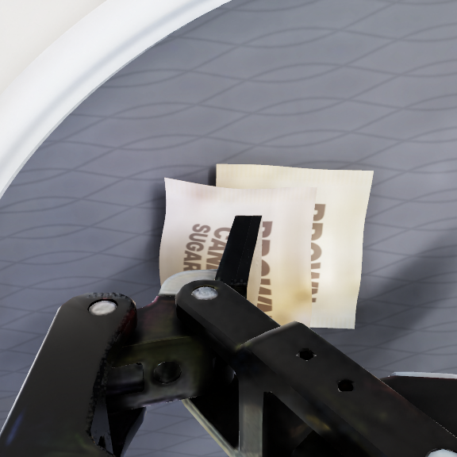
<question>pixel <74, 58> relative to the jaws, all three axes please</question>
<answer>Left 9.5 centimeters, up 4.8 centimeters, forward 1.4 centimeters</answer>
<question>side-to-side offset of pixel <13, 390> from fingertips</question>
<answer>Left 14.5 centimeters</answer>
<question>Pixel <89, 114> — depth?</question>
<answer>17.9 centimeters</answer>
<question>how much do we translate the arm in the plane at right angles to the fingers to target pixel <89, 114></question>
<answer>Left 9.8 centimeters, up 2.9 centimeters</answer>
<question>What's the end-effector-frame vertical offset between the gripper's line and pixel <13, 390>?</question>
<answer>Down 8.1 centimeters</answer>
